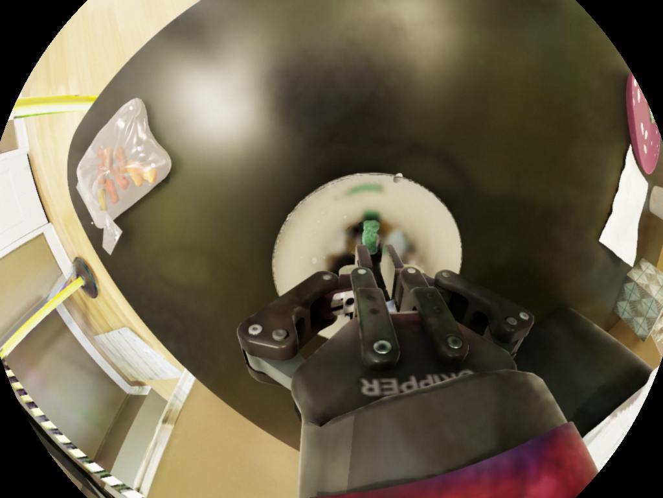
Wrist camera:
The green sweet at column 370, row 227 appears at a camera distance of 18 centimeters.
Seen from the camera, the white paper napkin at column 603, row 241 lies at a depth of 19 centimeters.
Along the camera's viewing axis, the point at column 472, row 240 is 20 centimeters out.
